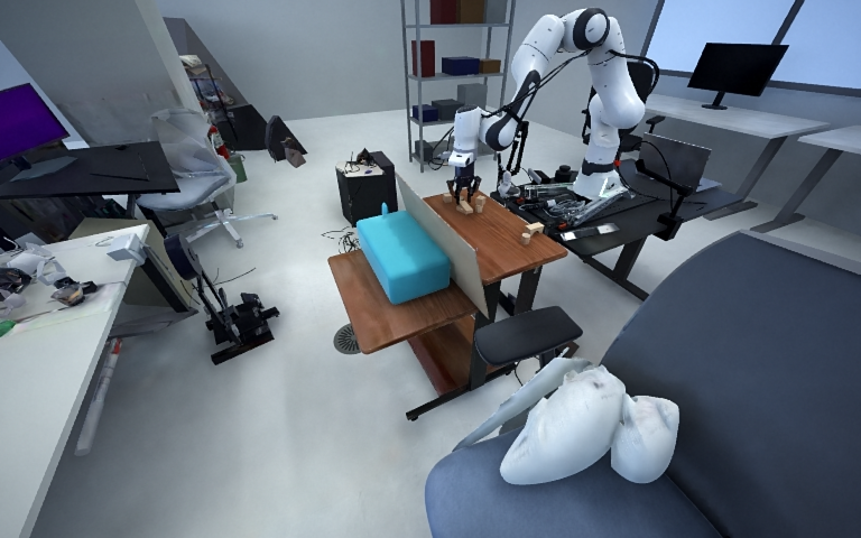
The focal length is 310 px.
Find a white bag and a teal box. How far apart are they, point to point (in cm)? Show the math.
White bag: at (644, 437), depth ≈ 57.7 cm
Teal box: at (406, 242), depth ≈ 108.8 cm
Gap across the image ≈ 64.0 cm
Depth gap = 108.8 - 57.7 = 51.1 cm
Distance = √(gap across the image² + depth gap²) = √(64.0² + 51.1²) = 81.9 cm
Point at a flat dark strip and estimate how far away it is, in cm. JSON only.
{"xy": [568, 235], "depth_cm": 116.2}
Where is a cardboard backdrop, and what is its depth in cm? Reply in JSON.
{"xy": [465, 266], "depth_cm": 90.4}
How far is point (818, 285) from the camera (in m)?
0.476
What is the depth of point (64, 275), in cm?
117.8
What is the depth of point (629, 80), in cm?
106.7
